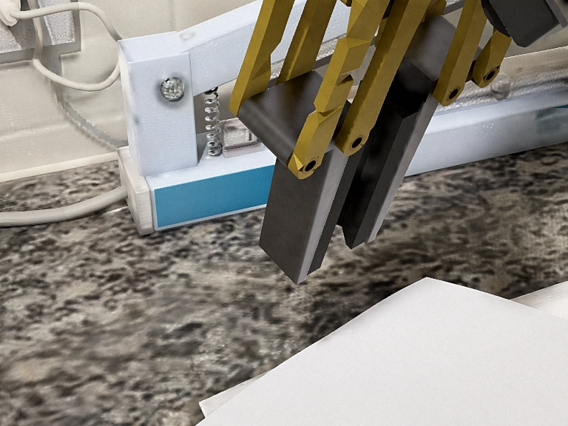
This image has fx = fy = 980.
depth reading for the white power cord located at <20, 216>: 51.8 cm
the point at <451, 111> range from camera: 56.3 cm
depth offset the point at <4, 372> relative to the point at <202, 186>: -7.8 cm
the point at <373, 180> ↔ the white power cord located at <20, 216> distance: 25.3 cm
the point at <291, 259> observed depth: 33.7 cm
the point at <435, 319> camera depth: 43.3 cm
